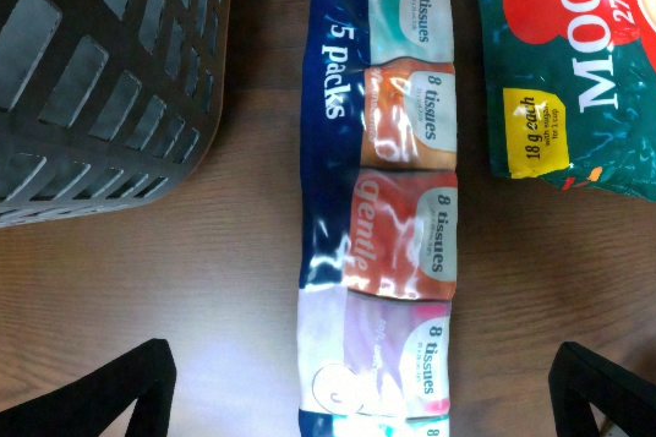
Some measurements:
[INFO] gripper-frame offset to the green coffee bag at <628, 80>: right 14 centimeters, up 8 centimeters and forward 11 centimeters
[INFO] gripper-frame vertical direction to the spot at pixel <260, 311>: down
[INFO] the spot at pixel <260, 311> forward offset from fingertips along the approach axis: 10 centimeters
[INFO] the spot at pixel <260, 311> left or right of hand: left
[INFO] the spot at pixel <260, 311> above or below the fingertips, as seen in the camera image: above
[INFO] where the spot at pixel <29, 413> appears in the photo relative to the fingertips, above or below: below
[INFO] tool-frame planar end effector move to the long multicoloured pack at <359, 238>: left 0 centimeters and up 1 centimeter
